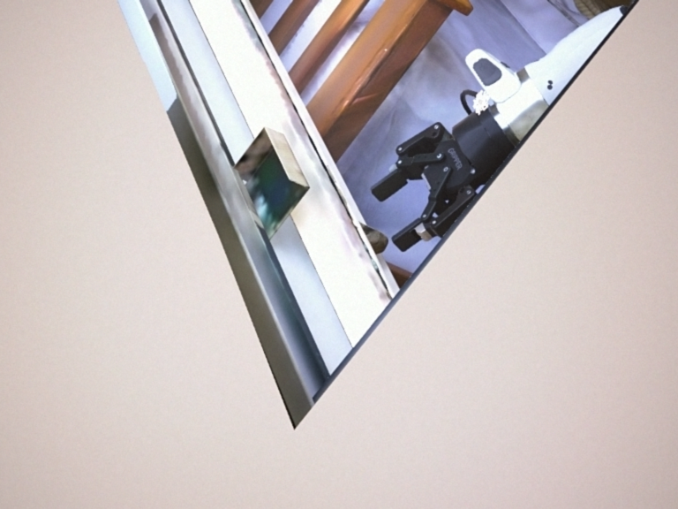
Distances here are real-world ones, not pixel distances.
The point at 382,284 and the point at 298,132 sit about 0.3 meters from each other.
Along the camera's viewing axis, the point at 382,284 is 2.0 meters out.
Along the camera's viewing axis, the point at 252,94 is 2.3 meters out.
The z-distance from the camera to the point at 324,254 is 2.1 meters.
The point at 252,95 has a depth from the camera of 2.3 meters.
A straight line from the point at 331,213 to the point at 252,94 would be 0.3 meters long.
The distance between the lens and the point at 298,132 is 2.2 meters.
